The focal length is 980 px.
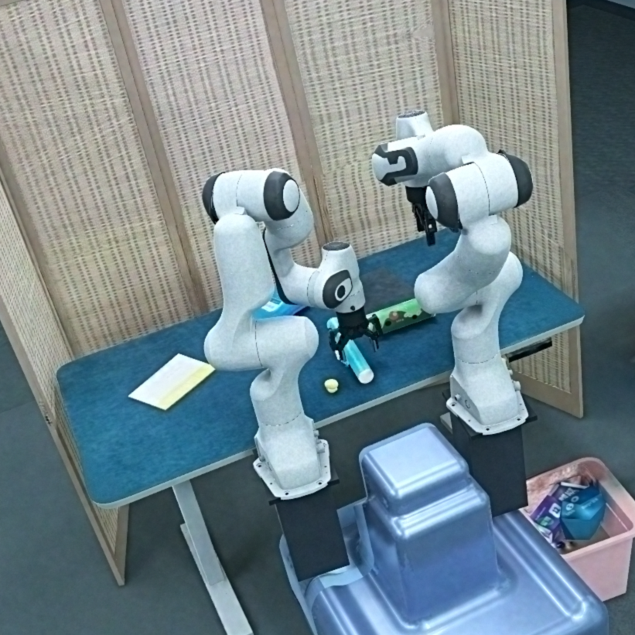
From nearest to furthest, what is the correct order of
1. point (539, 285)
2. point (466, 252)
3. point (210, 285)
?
point (466, 252) < point (539, 285) < point (210, 285)

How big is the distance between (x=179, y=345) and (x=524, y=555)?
1169 mm

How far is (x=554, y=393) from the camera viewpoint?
347.1 cm

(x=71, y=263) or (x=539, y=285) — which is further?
(x=71, y=263)

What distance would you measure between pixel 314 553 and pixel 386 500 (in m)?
0.347

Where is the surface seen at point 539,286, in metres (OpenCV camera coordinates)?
(0.642, -0.090, 2.828)

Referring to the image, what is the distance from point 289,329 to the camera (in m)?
2.154

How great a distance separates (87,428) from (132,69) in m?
1.048

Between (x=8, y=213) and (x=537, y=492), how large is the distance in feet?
5.681

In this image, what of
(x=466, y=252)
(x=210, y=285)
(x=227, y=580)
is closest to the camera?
(x=466, y=252)

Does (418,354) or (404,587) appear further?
(418,354)

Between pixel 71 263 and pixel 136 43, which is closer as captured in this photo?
pixel 136 43

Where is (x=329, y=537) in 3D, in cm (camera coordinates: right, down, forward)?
(3.1, 55.4, 245.2)

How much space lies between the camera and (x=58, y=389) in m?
2.973

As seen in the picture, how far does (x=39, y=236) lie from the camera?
301.1 centimetres

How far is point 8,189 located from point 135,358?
1.972ft

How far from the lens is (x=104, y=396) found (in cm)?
277.2

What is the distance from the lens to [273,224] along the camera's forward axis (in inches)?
88.31

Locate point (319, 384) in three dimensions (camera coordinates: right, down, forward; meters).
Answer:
(0.006, 0.180, 2.623)

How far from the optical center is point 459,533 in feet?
7.340

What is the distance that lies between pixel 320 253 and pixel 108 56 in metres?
0.948

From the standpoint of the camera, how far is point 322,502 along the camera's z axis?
94.09 inches

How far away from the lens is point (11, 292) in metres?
2.742
